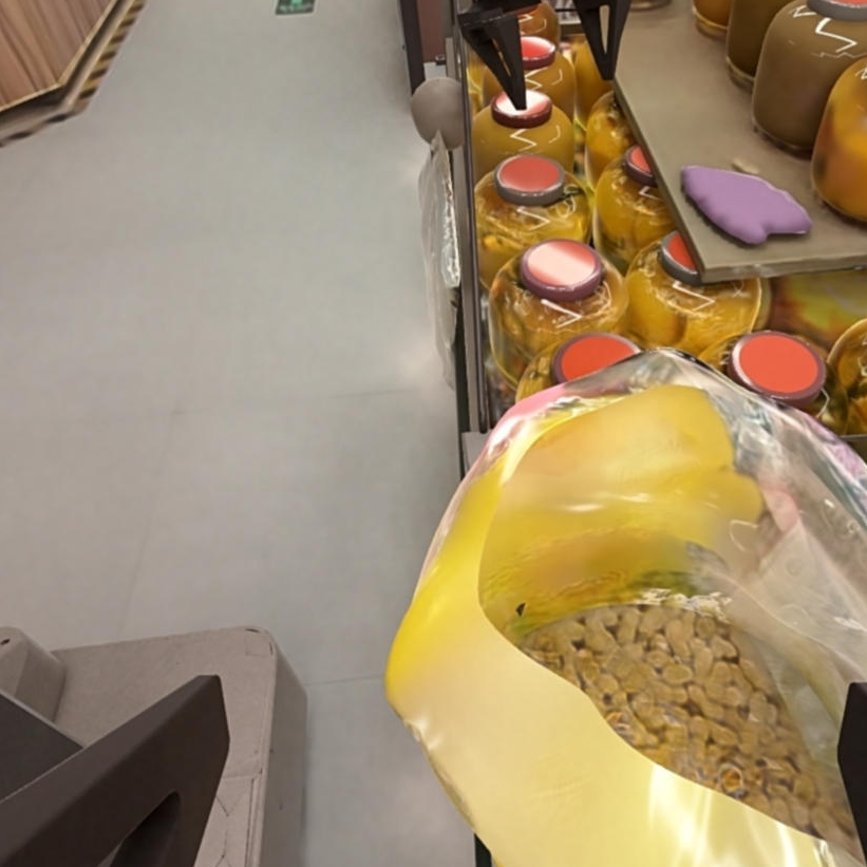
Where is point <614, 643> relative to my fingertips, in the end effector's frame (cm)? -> The fingertips will meet point <614, 643> after a gripper-frame move of 5.5 cm to the right, 26.1 cm down and 31.8 cm forward.
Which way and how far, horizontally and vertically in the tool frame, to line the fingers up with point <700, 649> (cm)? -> The sideways and vertical offset from the gripper's axis to point <700, 649> is 11.3 cm to the right and 26.9 cm down.
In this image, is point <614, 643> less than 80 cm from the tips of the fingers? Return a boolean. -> true
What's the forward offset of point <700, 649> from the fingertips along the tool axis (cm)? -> The forward distance from the fingertips along the gripper's axis to point <700, 649> is 32.3 cm.
